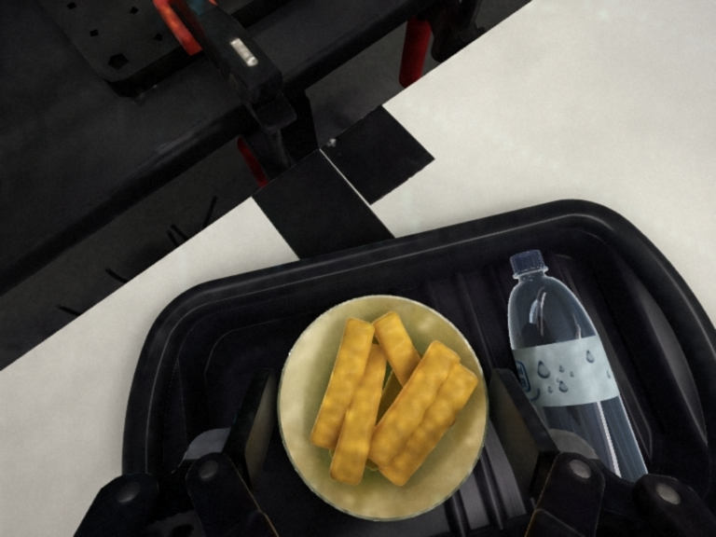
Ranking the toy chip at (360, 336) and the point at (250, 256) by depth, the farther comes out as the point at (250, 256).
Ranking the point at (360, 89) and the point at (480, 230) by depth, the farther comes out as the point at (360, 89).
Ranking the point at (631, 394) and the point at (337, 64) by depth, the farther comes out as the point at (337, 64).
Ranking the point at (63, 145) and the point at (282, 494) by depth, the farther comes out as the point at (63, 145).
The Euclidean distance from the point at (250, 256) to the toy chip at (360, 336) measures 8.7 centimeters.
